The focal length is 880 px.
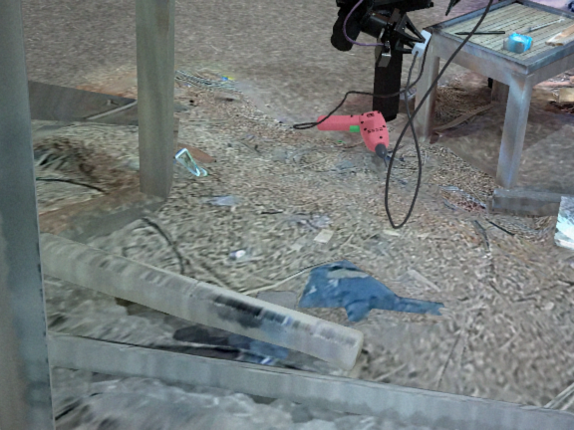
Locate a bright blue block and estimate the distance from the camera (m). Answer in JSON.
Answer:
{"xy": [519, 47], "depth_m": 2.164}

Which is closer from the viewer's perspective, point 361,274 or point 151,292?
point 151,292

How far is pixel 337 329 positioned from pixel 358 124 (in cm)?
96.1

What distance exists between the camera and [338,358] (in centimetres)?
164.7

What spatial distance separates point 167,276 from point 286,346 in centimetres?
28.5

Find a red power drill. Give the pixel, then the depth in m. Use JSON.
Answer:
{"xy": [371, 134], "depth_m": 2.399}

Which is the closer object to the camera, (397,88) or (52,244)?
(52,244)

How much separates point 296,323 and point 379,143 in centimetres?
84.4

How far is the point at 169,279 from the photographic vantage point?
176.4 cm

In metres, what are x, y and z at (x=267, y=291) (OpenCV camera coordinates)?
(-0.041, 0.161, 1.860)

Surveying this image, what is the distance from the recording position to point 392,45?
2161 mm

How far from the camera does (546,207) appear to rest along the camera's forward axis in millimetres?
2154

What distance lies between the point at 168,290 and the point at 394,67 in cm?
109.7

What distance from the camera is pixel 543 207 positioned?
2.156 metres

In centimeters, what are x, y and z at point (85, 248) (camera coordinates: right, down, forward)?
(-41.7, 6.9, 183.3)

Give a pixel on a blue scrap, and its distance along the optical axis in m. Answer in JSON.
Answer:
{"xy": [333, 277], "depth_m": 1.924}

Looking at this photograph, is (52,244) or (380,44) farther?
(380,44)

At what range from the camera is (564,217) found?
6.808ft

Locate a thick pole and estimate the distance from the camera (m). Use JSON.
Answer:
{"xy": [302, 337], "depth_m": 1.665}

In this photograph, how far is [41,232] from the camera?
1.874 m

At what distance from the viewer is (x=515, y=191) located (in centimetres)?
218.9
